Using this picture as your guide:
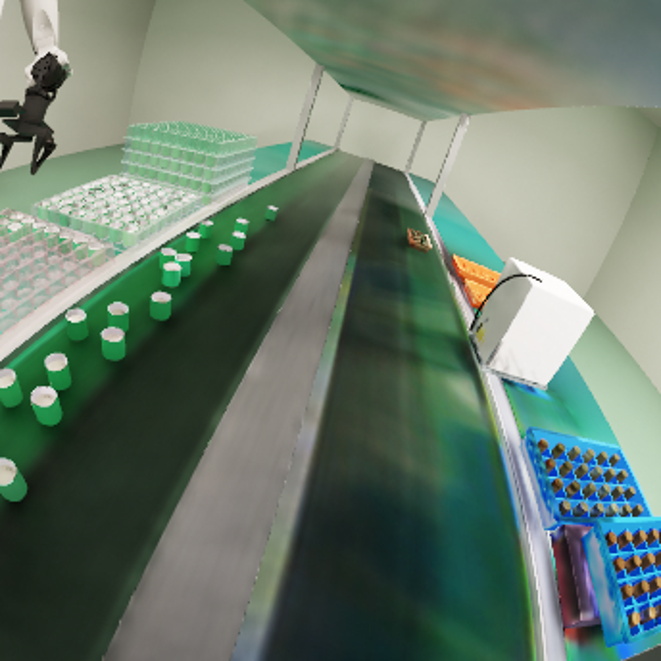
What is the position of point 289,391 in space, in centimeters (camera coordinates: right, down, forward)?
(-5.2, 7.7, 45.9)

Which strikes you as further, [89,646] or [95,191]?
[95,191]

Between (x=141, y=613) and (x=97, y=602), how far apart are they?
4.2 centimetres

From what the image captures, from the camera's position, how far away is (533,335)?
0.59 metres

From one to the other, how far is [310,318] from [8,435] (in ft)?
1.58

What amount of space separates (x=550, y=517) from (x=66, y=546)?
0.53 m

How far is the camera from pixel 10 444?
261 mm

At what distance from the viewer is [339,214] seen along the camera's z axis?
120.2cm

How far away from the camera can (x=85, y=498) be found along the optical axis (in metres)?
0.26

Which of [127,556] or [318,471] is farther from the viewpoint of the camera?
[318,471]

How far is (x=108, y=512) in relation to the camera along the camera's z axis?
0.26 meters

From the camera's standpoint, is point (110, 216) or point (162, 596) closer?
point (162, 596)

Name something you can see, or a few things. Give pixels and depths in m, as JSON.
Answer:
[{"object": "green pod", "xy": [0, 473], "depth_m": 0.215}, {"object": "full clear tray", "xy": [146, 239], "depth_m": 0.635}]

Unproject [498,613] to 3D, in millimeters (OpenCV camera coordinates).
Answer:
(180, 303, 277)

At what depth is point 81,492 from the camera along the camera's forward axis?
26.5 centimetres

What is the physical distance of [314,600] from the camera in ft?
0.86

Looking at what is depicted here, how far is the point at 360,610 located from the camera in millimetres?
265

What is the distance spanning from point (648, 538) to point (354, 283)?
0.75m
